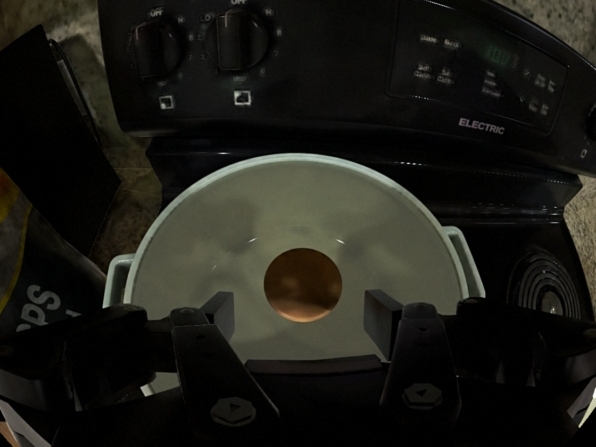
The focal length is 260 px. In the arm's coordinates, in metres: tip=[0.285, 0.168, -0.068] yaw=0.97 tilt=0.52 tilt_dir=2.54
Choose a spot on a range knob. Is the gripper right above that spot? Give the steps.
Range knob: pixel (223, 37)
Spot straight below the gripper: (298, 311)
Error right in the image ~ -0.050 m
Error up in the image ~ 0.150 m
Image right, in the arm's axes = (cos(yaw), sin(yaw)) = (cos(0.97), sin(0.97)) = (0.565, 0.825)
Image up, in the arm's axes = (-sin(yaw), cos(yaw)) = (-0.825, 0.565)
Move = error right * image right + error up * image up = -0.050 * (0.565, 0.825) + 0.150 * (-0.825, 0.565) = (-0.152, 0.043) m
Target = tip + move = (0.285, 0.168) + (-0.152, 0.043) = (0.133, 0.211) m
Distance to move = sqrt((-0.152)**2 + 0.043**2) = 0.158 m
Lined up (within 0.02 m)? 0.158 >= 0.02, so no
